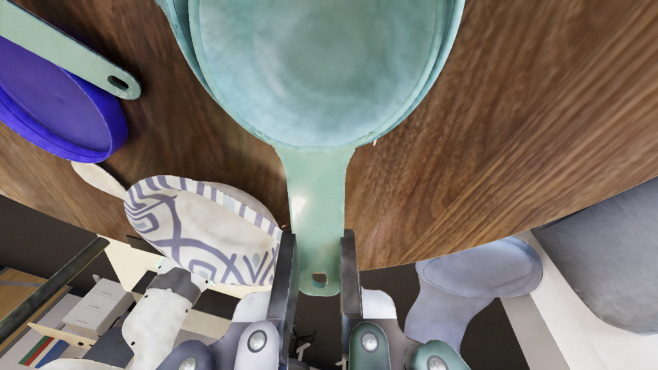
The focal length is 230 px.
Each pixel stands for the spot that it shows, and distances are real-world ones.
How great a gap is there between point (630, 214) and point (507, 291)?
2.268 feet

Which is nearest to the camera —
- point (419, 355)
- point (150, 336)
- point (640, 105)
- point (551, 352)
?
point (419, 355)

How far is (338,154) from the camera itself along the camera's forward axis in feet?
0.27

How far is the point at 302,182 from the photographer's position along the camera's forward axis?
89 millimetres

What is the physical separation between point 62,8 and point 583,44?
0.28 m

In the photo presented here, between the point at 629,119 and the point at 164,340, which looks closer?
the point at 629,119

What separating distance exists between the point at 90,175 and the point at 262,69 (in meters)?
0.23

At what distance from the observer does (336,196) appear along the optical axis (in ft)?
0.30

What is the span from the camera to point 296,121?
104mm

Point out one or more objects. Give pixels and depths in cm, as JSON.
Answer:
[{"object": "wooden spoon", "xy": [111, 185], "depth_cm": 21.8}, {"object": "teal utensil", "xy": [11, 22], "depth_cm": 11.6}]

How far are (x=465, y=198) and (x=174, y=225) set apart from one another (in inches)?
10.47

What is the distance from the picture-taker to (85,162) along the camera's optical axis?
0.600ft

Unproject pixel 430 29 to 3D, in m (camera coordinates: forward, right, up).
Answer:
(0.074, 0.033, 0.051)

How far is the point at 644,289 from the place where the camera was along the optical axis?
0.76 meters

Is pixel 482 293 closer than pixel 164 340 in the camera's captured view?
No

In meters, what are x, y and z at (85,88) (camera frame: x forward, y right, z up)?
(0.142, -0.153, 0.061)

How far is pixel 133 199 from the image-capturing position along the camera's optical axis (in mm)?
166

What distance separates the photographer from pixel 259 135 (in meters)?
0.08
